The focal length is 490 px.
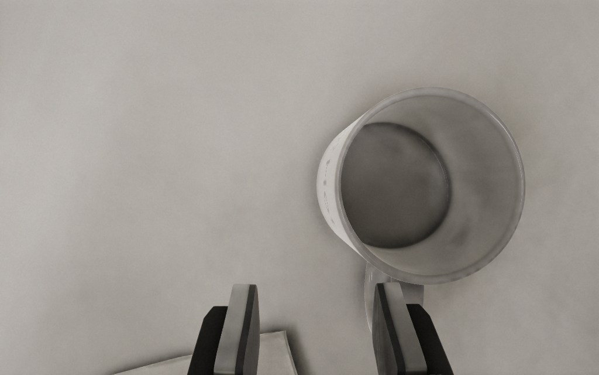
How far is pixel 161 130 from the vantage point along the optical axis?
0.295 metres

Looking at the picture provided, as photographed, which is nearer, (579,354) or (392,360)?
(392,360)

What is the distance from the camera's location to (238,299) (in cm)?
13.1

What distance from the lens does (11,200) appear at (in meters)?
0.295

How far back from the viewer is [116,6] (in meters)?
0.293

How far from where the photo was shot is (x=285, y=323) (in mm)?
298

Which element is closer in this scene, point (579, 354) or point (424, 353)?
point (424, 353)

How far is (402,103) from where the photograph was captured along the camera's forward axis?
0.217 m

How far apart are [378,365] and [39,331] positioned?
0.247 metres

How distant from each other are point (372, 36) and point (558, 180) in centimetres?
14.3

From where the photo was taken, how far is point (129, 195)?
296mm

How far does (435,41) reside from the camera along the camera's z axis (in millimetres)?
295

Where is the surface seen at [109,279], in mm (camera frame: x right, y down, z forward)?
(-116, 56, 297)

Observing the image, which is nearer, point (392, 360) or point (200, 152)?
point (392, 360)

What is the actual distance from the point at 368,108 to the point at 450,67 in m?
0.055

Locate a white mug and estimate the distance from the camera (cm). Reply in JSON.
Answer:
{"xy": [422, 208], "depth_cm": 29.0}

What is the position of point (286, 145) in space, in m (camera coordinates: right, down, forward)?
(-0.008, -0.025, 0.296)

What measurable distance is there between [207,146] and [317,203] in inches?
2.95
